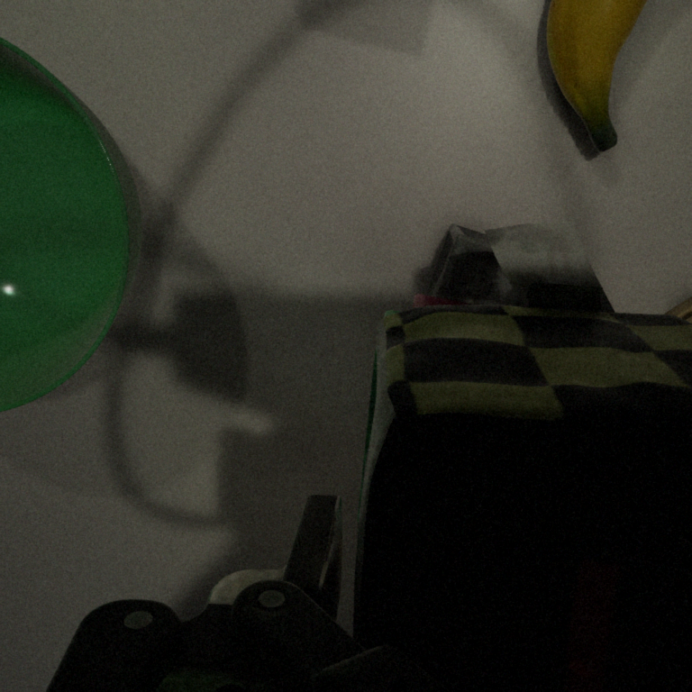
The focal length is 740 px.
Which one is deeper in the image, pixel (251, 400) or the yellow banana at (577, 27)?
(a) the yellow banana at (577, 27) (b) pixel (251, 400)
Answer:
b
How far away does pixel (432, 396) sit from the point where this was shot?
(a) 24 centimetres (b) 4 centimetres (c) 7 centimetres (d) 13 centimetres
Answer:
d
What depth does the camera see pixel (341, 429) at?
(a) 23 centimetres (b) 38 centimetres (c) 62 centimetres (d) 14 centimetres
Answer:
b
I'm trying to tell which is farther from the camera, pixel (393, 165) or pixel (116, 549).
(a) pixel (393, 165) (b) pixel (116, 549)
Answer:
b
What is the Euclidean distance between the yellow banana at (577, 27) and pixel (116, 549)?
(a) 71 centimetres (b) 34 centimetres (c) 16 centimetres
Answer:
b
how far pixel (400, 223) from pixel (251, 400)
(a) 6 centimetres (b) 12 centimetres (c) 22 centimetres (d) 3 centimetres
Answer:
b
